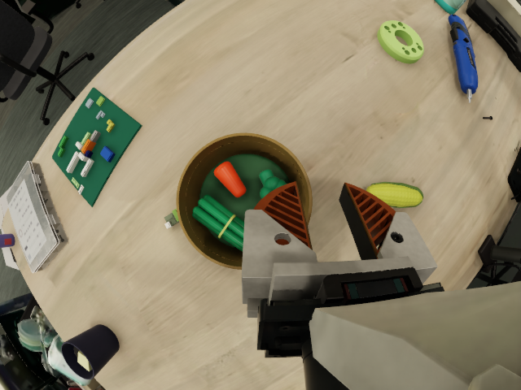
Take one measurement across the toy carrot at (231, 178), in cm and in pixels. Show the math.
True size ≈ 3.9 cm
Endpoints: (219, 165), (244, 192)
Apparent size = √((244 - 219)² + (192 - 165)²) = 37 px
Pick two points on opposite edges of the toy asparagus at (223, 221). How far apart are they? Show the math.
True size ≈ 2.9 cm
Endpoints: (215, 233), (231, 212)
Apparent size = √((231 - 215)² + (233 - 212)²) = 26 px
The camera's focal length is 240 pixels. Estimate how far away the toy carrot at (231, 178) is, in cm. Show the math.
Depth = focal length × true size / apparent size = 240 × 3.9 / 37 = 25.3 cm
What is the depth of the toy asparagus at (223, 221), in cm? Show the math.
Depth = focal length × true size / apparent size = 240 × 2.9 / 26 = 26.8 cm
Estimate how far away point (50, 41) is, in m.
0.83
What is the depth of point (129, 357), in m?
0.32
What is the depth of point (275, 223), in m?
0.14
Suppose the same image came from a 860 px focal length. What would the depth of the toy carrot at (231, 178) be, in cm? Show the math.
Depth = focal length × true size / apparent size = 860 × 3.9 / 37 = 90.6 cm
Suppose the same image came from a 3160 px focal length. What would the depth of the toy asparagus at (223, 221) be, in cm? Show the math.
Depth = focal length × true size / apparent size = 3160 × 2.9 / 26 = 352.5 cm
